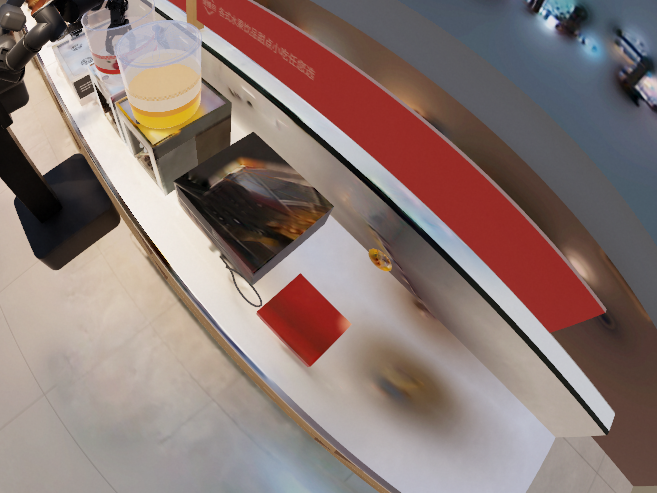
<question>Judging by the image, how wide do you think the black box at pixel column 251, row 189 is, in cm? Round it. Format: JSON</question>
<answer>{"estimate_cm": 41}</answer>
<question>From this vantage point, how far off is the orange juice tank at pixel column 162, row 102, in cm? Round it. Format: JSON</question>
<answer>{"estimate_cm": 101}</answer>
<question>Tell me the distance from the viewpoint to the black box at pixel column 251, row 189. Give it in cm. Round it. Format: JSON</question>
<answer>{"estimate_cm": 121}</answer>
